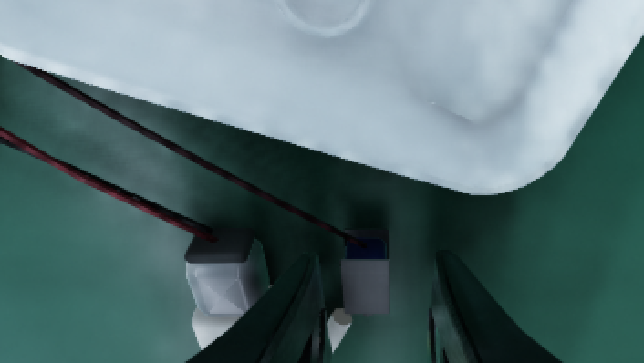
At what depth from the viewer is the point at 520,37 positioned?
6.6 centimetres

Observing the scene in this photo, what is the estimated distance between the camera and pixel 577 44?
0.197 ft

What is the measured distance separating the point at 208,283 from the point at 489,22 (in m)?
0.072

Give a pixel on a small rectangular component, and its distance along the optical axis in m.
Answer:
(356, 276), 0.094 m

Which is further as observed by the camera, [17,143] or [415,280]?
[415,280]

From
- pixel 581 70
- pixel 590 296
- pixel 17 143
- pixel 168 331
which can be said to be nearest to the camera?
pixel 581 70

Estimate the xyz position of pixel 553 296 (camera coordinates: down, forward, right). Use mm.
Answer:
(29, 108, 58)

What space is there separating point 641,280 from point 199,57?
10.8cm

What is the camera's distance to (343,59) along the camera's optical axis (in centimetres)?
7.7

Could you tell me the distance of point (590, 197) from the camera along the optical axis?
0.091m

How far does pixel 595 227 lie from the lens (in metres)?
0.095

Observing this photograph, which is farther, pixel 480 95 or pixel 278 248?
pixel 278 248

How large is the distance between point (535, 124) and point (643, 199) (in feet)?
0.148

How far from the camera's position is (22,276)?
121mm

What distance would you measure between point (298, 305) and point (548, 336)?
7.9cm

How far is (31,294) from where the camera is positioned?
0.124 m

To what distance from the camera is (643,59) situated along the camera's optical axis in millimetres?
75

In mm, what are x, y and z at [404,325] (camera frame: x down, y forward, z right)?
(38, 118, 22)
